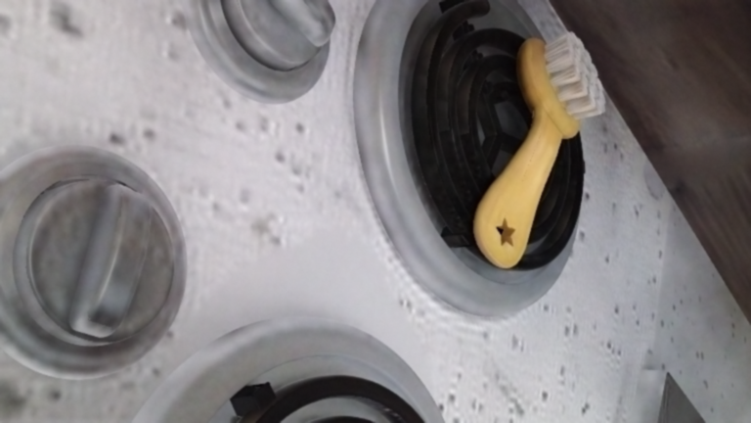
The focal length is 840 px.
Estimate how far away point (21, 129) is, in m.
0.192
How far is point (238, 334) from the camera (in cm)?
22.2
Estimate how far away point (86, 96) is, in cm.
20.6
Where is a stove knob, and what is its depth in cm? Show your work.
Pixel: (80, 297)
Edges: (93, 180), (93, 345)
Size in pixels = 345 − 180 = 165 px
Actual size ≈ 3.7 cm
Depth = focal length × actual size / size in pixels = 840 × 3.7 / 165 = 18.8 cm
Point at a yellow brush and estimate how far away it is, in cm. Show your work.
Pixel: (545, 79)
Edges: (512, 267), (574, 33)
Size in pixels = √((574 − 512)² + (267 − 33)²) = 242 px
Actual size ≈ 9.1 cm
Depth = focal length × actual size / size in pixels = 840 × 9.1 / 242 = 31.6 cm
